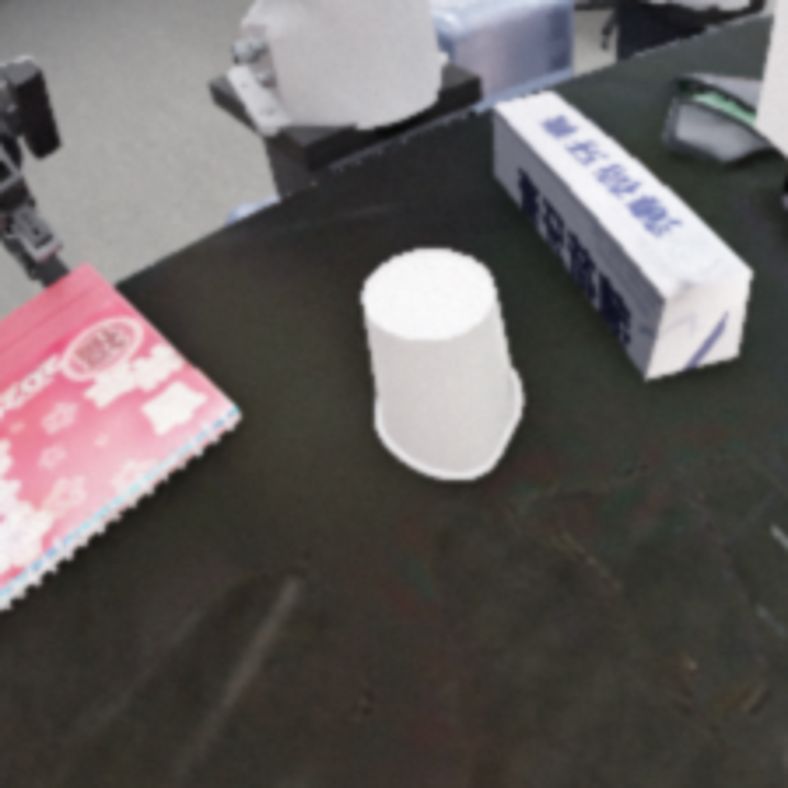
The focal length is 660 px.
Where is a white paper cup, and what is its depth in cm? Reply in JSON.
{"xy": [457, 418], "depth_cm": 27.6}
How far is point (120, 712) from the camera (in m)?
0.240
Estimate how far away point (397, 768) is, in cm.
21.7
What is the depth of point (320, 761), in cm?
22.2
